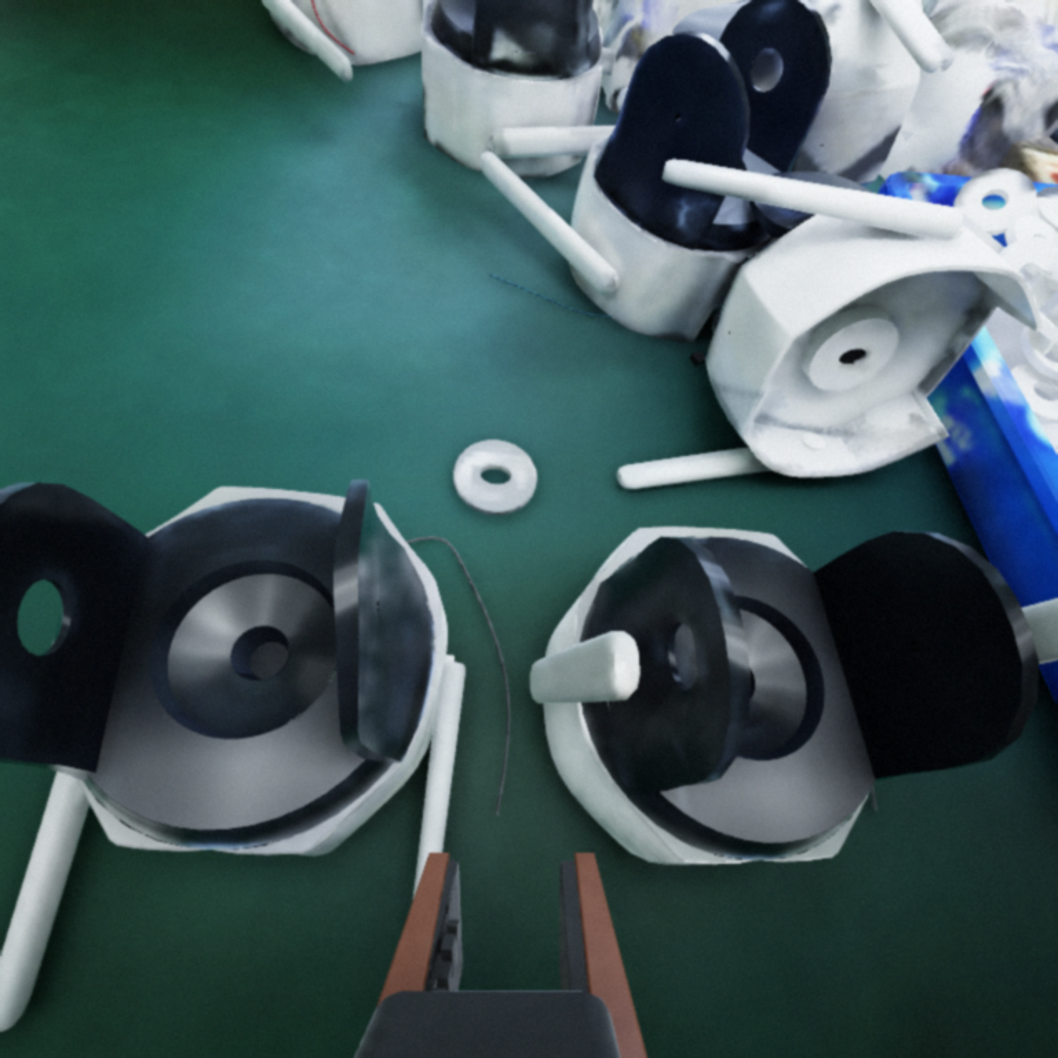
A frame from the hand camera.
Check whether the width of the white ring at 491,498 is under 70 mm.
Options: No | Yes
Yes

